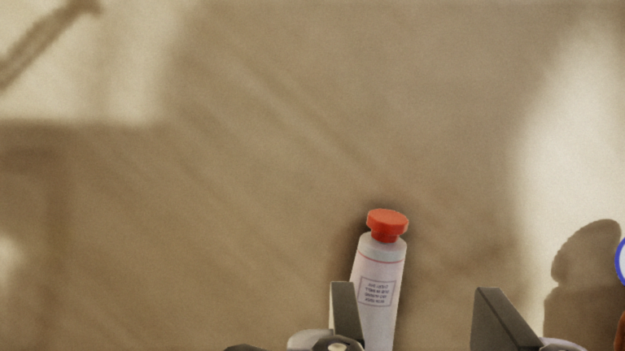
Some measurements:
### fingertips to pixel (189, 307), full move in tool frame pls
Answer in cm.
8.8 cm left; 3.3 cm down; 6.9 cm forward

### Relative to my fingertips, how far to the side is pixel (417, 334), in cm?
1.6 cm right

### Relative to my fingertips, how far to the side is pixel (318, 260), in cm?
2.9 cm left

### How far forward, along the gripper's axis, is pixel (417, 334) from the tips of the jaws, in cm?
6.8 cm

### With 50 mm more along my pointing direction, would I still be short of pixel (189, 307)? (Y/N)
Y

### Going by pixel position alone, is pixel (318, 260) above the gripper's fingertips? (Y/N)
Y

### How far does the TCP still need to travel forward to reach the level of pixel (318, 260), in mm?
68 mm

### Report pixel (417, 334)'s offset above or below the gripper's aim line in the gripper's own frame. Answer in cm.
4.5 cm down

